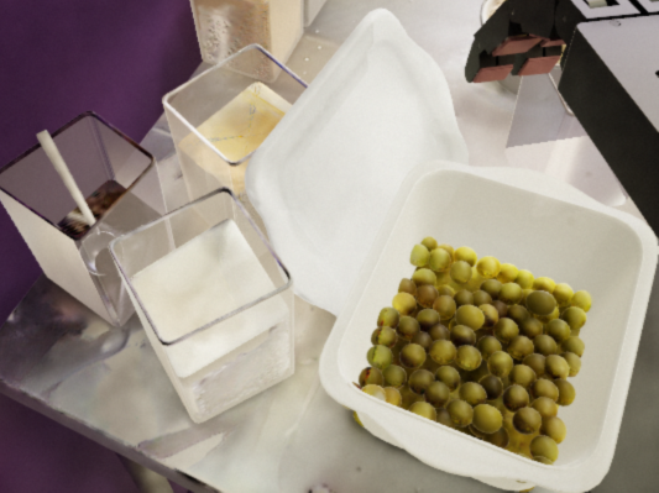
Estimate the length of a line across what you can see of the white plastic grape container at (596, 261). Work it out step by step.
Real size ~ 18.6 cm
Edge pixels: (356, 279), (634, 365)
Size in pixels = sqrt((634 - 356)**2 + (365 - 279)**2) = 291 px
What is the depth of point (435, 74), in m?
0.662
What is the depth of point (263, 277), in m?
0.543
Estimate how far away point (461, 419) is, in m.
0.525
